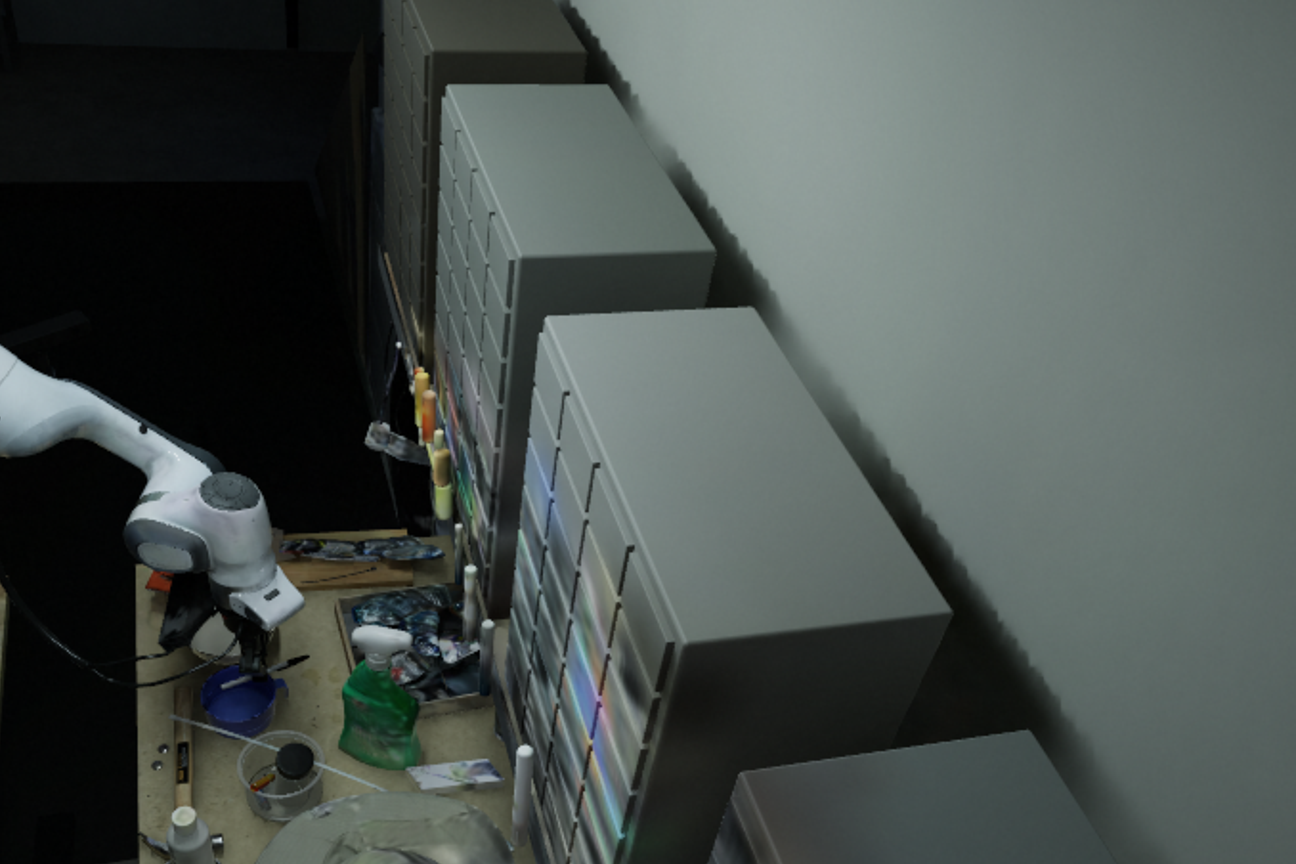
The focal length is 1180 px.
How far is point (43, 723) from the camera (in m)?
2.826
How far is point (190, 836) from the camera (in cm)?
142.1
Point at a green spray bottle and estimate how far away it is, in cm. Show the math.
Location: (375, 725)
Opposite edges: (344, 712), (418, 717)
Span in pixels = √((418 - 344)² + (717 - 712)²) = 74 px
Real span ≈ 10.9 cm
Distance from the camera = focal length · real span / span in pixels = 1180 · 10.9 / 74 = 173.8 cm
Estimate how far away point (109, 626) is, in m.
3.078
